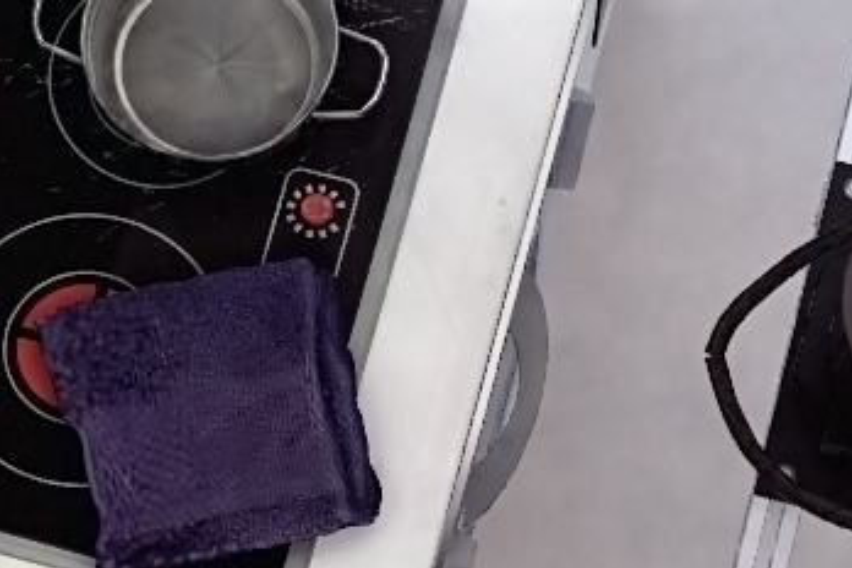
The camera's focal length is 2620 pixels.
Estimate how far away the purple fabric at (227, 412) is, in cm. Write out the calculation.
Physical size ≈ 10.6 cm
Opposite edges: (81, 445), (357, 383)
Size in pixels = √((357 - 81)² + (445 - 383)²) = 283 px
Distance from the camera = focal length · physical size / size in pixels = 2620 · 10.6 / 283 = 98.1 cm
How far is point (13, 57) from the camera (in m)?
1.026
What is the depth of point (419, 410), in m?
1.009
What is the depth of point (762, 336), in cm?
172.3
